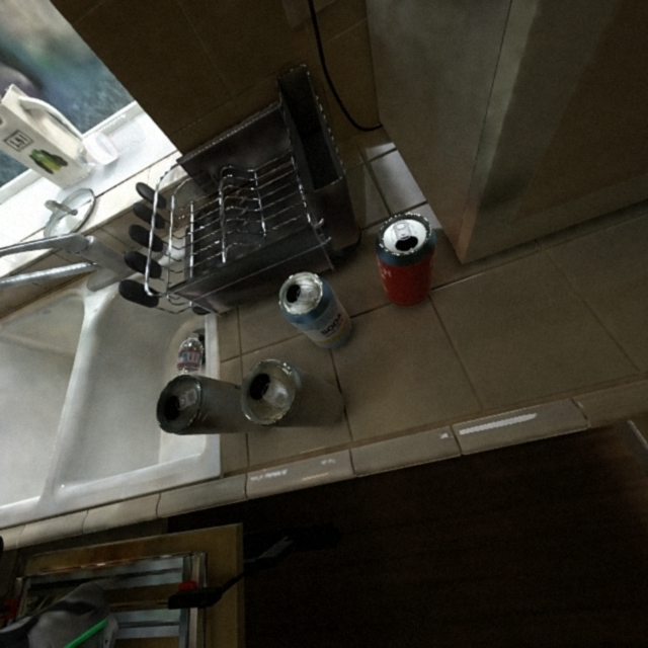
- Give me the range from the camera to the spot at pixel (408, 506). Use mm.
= 1016
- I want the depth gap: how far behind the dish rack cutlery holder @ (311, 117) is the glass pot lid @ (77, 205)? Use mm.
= 142
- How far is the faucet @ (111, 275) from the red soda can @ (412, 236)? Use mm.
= 722
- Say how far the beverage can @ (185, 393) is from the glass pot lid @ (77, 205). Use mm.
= 705
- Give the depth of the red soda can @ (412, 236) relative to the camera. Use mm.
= 268
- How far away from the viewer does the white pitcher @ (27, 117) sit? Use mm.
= 593
